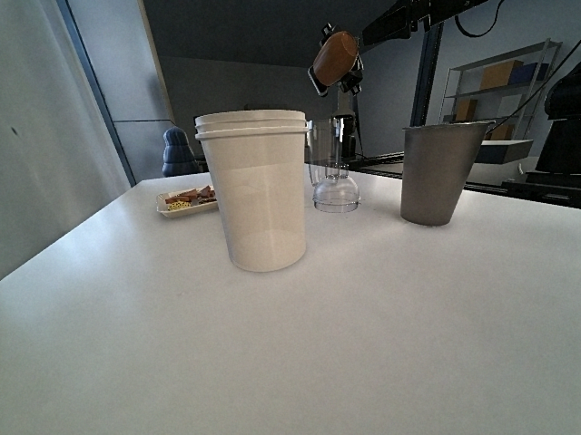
[request] Under 60 cm from the camera, the clear dome seen at (338, 195)? Return JSON.
[reply] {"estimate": true}
[request] Using depth, how far is the white plastic cup seen at (254, 190) from the clear dome seen at (338, 195), in cm? Round it. Return JSON.
[reply] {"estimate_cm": 19}
[request] Who's closer to the camera, the white plastic cup seen at (254, 190) or the surface at (577, 188)? Return JSON.
[reply] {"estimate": "white plastic cup seen at (254, 190)"}
[request] What's the camera-distance offset of the brown wooden cup seen at (344, 48) beyond the grey metal cup seen at (425, 158), in cm? Round it. Return JSON.
[reply] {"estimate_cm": 15}
[request] Would you say the surface at (516, 235) is behind the surface at (474, 201), depth-wise, from the camera's view? Return JSON.
[reply] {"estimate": false}
[request] How far back from the lens is the surface at (455, 238), in cm? Round it. Return JSON.
[reply] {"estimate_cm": 23}
[request] Could you estimate how much farther the surface at (141, 305) is from the camera than the surface at (386, 377), in cm? Round it. Return JSON.
[reply] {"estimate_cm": 6}
[request] Estimate the distance from the camera to the surface at (487, 367). Report lengths in cm. Round it. Return JSON.
[reply] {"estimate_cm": 10}
